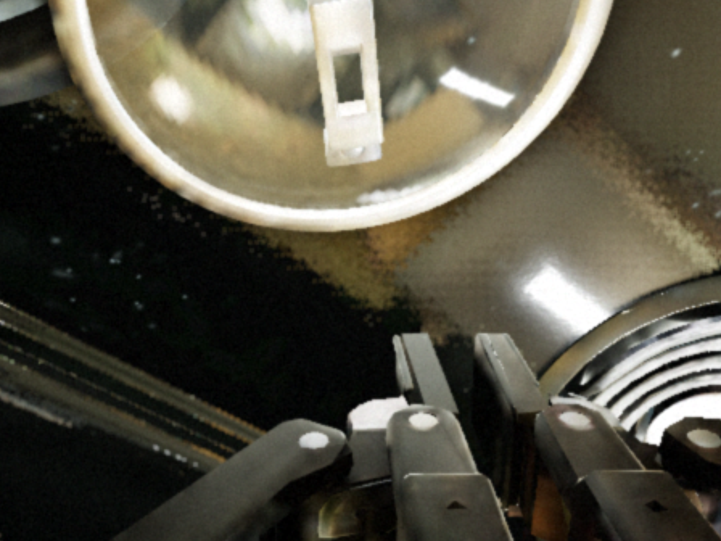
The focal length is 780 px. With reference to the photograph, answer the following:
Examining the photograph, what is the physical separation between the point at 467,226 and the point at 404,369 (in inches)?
7.30

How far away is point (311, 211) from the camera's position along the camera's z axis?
30.6cm

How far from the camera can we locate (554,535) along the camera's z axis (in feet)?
0.43

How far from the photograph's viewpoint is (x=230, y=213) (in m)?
0.30

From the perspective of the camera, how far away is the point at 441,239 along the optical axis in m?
0.33

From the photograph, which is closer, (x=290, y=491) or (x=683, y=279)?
(x=290, y=491)

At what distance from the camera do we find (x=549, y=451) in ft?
0.40

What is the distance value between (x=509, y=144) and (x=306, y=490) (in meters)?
0.21

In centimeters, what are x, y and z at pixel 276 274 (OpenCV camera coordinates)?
(-3.6, 0.2, 33.1)

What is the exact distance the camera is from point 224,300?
33.5cm

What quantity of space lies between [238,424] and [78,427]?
0.256ft

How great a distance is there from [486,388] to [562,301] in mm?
218

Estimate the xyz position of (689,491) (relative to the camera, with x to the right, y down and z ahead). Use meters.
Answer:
(0.049, 0.033, 0.120)

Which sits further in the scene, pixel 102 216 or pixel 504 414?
pixel 102 216

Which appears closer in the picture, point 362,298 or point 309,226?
point 309,226

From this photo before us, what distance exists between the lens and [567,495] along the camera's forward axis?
113 millimetres

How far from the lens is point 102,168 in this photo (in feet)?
0.95

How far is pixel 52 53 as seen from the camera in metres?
0.26

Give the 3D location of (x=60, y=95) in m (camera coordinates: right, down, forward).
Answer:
(-0.106, -0.062, 0.271)

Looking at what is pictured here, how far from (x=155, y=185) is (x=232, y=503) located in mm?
214

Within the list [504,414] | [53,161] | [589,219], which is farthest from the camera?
[589,219]

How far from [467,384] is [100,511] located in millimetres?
182

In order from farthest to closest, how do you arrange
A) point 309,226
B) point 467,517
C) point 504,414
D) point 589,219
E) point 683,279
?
point 683,279, point 589,219, point 309,226, point 504,414, point 467,517
